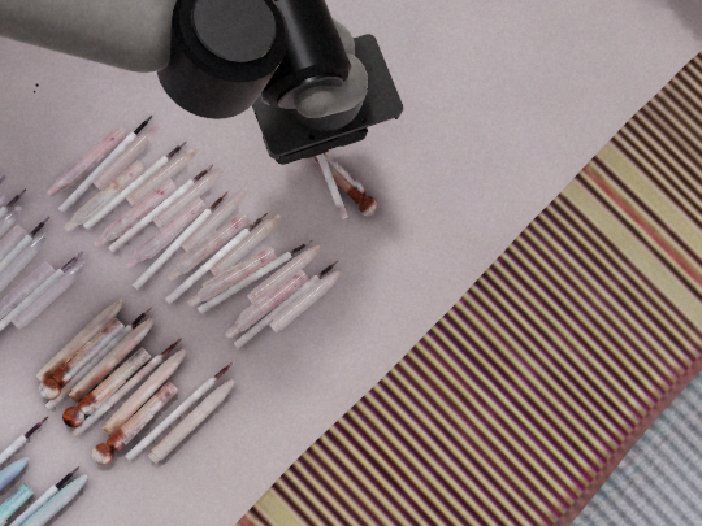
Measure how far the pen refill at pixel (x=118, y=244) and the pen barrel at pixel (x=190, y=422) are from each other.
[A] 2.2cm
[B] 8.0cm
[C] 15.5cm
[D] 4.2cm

[C]

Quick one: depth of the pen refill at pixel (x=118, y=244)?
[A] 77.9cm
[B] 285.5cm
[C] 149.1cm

[A]

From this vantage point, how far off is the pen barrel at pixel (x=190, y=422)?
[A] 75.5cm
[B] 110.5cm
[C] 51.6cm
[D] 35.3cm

[A]

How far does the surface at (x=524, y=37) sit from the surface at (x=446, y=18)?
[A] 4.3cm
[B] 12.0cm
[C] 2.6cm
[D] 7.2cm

[D]

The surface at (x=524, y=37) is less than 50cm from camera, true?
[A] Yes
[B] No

[B]

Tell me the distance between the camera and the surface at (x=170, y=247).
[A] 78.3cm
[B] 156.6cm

[A]

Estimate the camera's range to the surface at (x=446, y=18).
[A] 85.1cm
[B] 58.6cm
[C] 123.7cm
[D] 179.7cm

[A]

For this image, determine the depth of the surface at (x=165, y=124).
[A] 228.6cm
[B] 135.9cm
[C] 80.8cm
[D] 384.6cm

[C]

